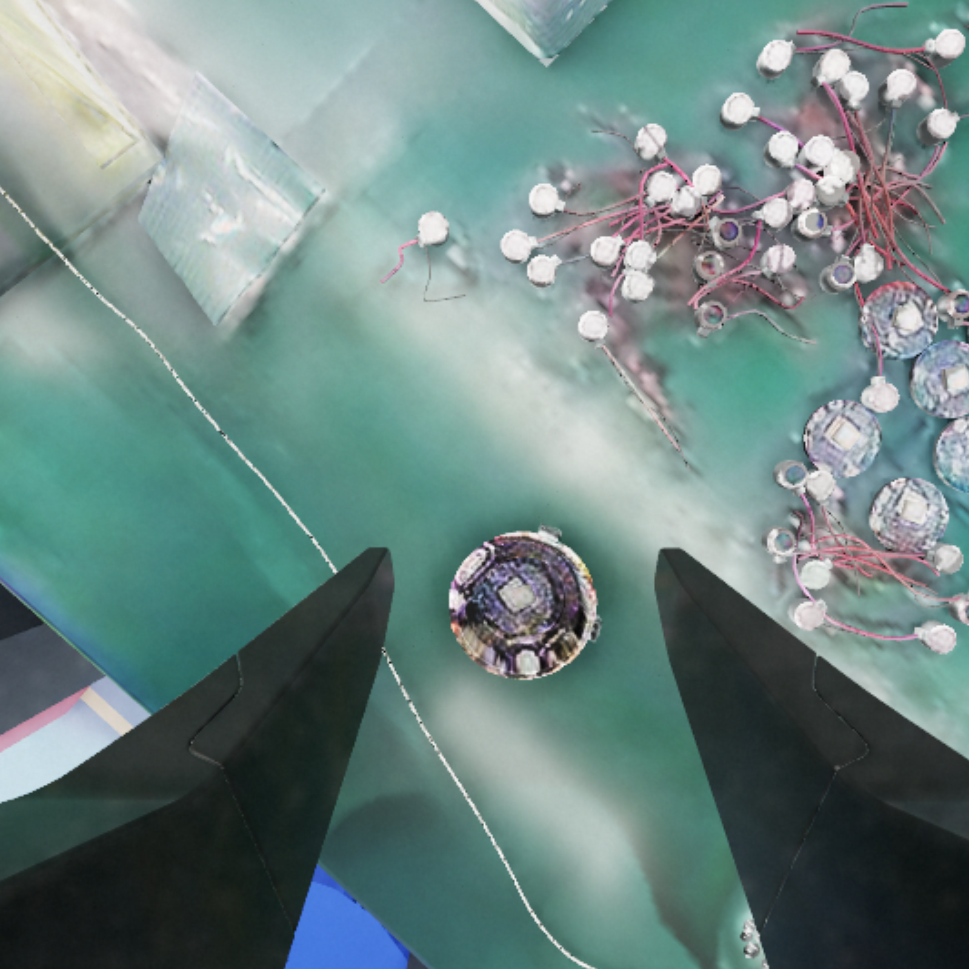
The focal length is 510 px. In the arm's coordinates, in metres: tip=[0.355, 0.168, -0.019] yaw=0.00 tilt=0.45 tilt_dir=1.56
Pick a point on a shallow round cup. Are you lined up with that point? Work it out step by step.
Shallow round cup: at (519, 659)
Going straight down, the gripper lands at: (522, 540)
Offset right in the picture ≈ -0.001 m
Offset up in the picture ≈ -0.033 m
Picture right, in the arm's axes = (cos(yaw), sin(yaw)) = (cos(0.00), sin(0.00)) = (1.000, 0.000)
Picture up, in the arm's axes = (-sin(yaw), cos(yaw)) = (0.000, 1.000)
Move = offset right * picture right + offset up * picture up = -0.001 * (1.000, 0.000) + (-0.033) * (0.000, 1.000) = (-0.001, -0.033) m
Target = tip + move = (0.355, 0.168) + (-0.001, -0.033) = (0.354, 0.135) m
Length of the move = sqrt((-0.001)^2 + (-0.033)^2) = 0.033 m
Lined up (within 0.02 m)? 0.033 >= 0.02, so no
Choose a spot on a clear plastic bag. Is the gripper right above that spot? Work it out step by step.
Clear plastic bag: at (248, 213)
Going straight down, the gripper lands at: (522, 540)
Offset right in the picture ≈ -0.072 m
Offset up in the picture ≈ 0.086 m
Picture right, in the arm's axes = (cos(yaw), sin(yaw)) = (cos(0.00), sin(0.00)) = (1.000, 0.000)
Picture up, in the arm's axes = (-sin(yaw), cos(yaw)) = (0.000, 1.000)
Move = offset right * picture right + offset up * picture up = -0.072 * (1.000, 0.000) + 0.086 * (0.000, 1.000) = (-0.072, 0.086) m
Target = tip + move = (0.355, 0.168) + (-0.072, 0.086) = (0.283, 0.254) m
Length of the move = sqrt((-0.072)^2 + 0.086^2) = 0.112 m
Lined up (within 0.02 m)? 0.112 >= 0.02, so no
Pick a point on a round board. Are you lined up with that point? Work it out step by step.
Round board: at (964, 442)
Going straight down, the gripper lands at: (522, 540)
Offset right in the picture ≈ 0.121 m
Offset up in the picture ≈ 0.025 m
Picture right, in the arm's axes = (cos(yaw), sin(yaw)) = (cos(0.00), sin(0.00)) = (1.000, 0.000)
Picture up, in the arm's axes = (-sin(yaw), cos(yaw)) = (0.000, 1.000)
Move = offset right * picture right + offset up * picture up = 0.121 * (1.000, 0.000) + 0.025 * (0.000, 1.000) = (0.121, 0.025) m
Target = tip + move = (0.355, 0.168) + (0.121, 0.025) = (0.476, 0.193) m
Length of the move = sqrt(0.121^2 + 0.025^2) = 0.124 m
Lined up (within 0.02 m)? 0.124 >= 0.02, so no
